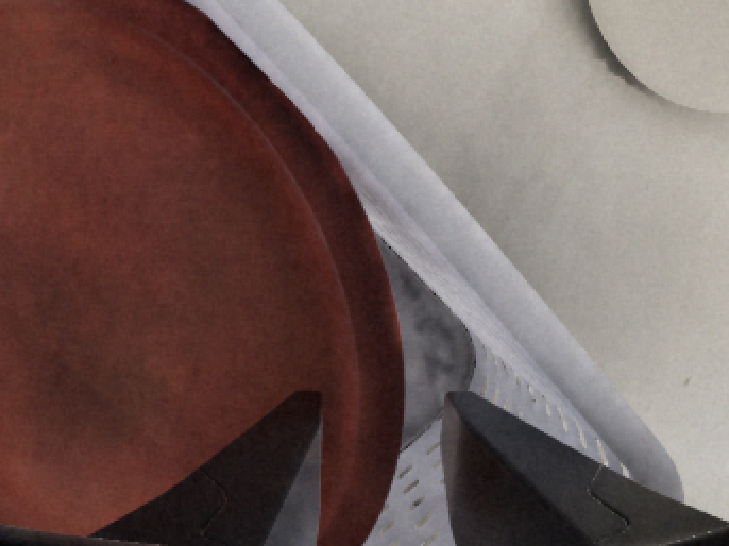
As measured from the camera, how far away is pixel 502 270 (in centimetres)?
7.8

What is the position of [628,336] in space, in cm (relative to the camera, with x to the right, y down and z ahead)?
(6.8, 1.8, 17.3)

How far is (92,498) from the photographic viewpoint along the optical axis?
0.496 ft

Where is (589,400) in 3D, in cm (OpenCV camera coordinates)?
(2.7, 1.6, 8.0)

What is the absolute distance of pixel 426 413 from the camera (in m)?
0.172

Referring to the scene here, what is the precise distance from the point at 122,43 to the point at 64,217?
38mm

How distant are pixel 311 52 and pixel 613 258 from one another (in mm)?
121

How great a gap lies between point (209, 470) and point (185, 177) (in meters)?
0.062

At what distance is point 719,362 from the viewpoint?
6.90 inches

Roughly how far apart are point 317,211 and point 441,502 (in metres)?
0.072

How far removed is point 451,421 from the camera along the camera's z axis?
10.0 cm

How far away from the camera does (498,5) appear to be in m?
0.161

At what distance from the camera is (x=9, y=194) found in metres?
0.133

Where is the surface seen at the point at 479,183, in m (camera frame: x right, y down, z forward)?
(0.028, -0.021, 0.167)

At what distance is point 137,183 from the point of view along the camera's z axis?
0.122 metres

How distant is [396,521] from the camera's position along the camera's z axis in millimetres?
148
